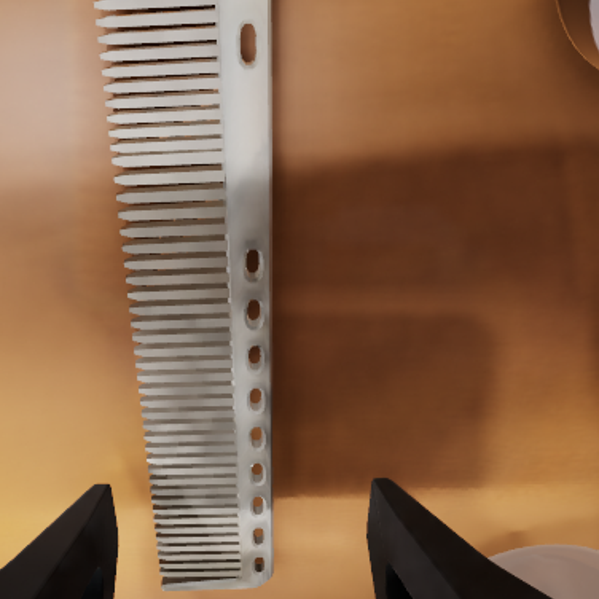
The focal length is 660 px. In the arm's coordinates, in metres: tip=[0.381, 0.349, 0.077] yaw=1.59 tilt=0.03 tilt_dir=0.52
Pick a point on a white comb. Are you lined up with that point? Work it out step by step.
White comb: pixel (219, 446)
Where the gripper would land: (237, 427)
Error right in the image: about -0.004 m
Error up in the image: about -0.005 m
Image right, in the arm's axes = (cos(yaw), sin(yaw)) = (cos(1.59), sin(1.59)) = (-0.019, 1.000)
Image up, in the arm's axes = (-sin(yaw), cos(yaw)) = (-1.000, -0.019)
Move = error right * image right + error up * image up = -0.004 * (-0.019, 1.000) + (-0.005) * (-1.000, -0.019) = (0.005, -0.004) m
New position = tip + move = (0.381, 0.349) + (0.005, -0.004) = (0.386, 0.345) m
Length of the move = sqrt(0.005^2 + (-0.004)^2) = 0.006 m
Lined up (within 0.02 m)? 0.006 < 0.02, so yes
